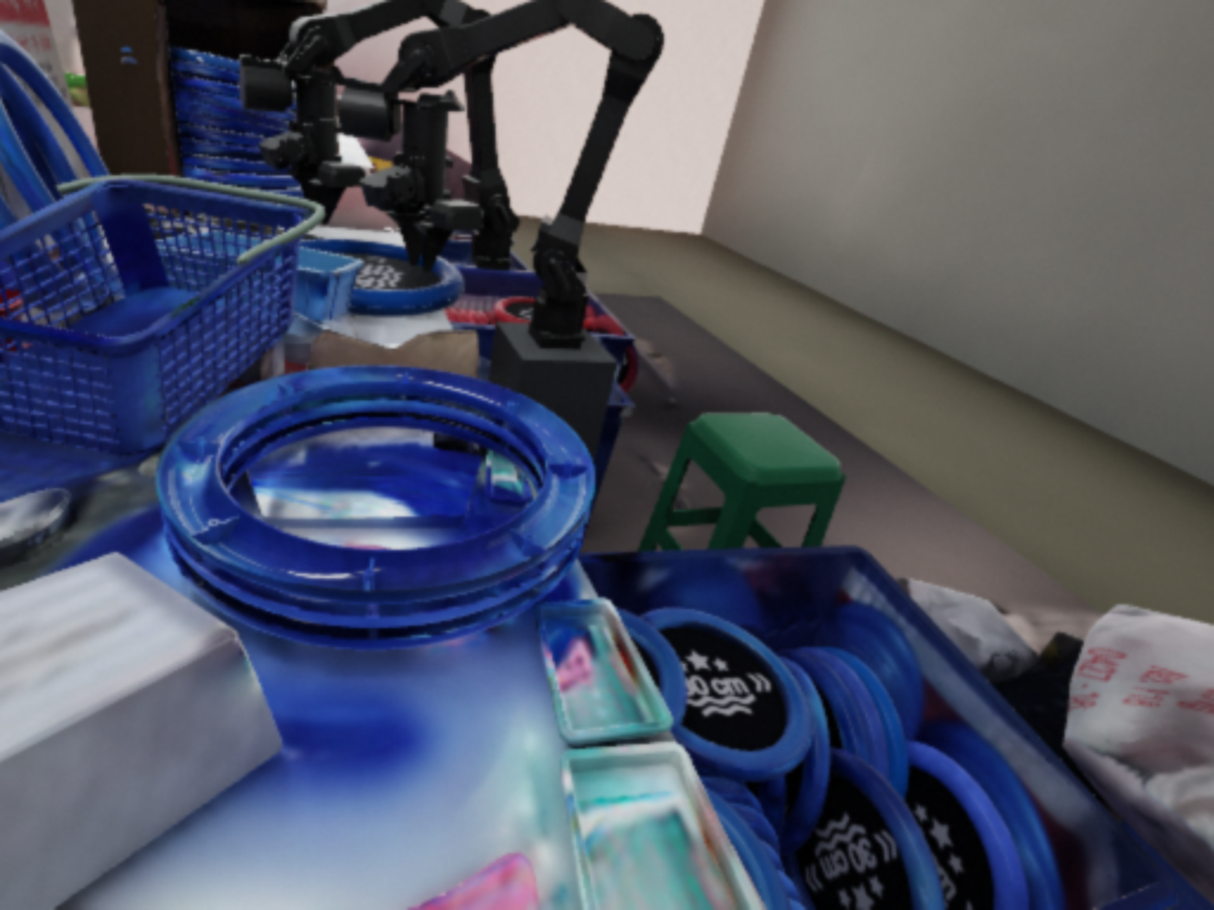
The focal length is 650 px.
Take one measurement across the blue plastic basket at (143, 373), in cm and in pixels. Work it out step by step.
Real span ≈ 23.9 cm
Edges: (70, 445), (117, 175)
Apparent span = √((117 - 70)² + (445 - 175)²) = 274 px
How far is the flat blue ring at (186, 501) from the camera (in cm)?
44.9
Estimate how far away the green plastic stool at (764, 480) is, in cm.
143.2
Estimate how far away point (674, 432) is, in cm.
244.0
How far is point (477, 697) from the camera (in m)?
0.38
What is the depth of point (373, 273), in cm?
100.8
